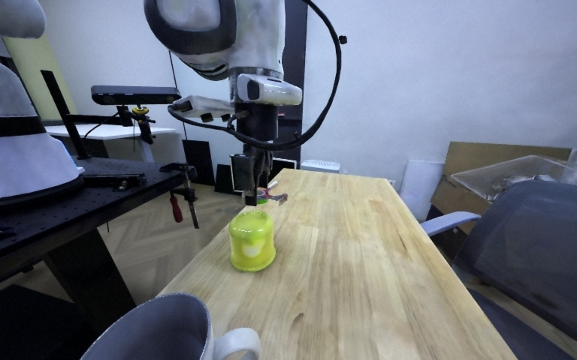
In three-dimensional space, how far apart are the yellow-green mug @ 261,250 and the tape dispenser @ 275,202?
9.2 cm
Find the distance between the tape dispenser @ 275,202 and the camera.
32.7 cm
how far is it point 19,210 to point 212,89
186.5 cm
What's the camera-distance offset of point 173,172 beyond the yellow-green mug @ 261,250?
24.3 cm
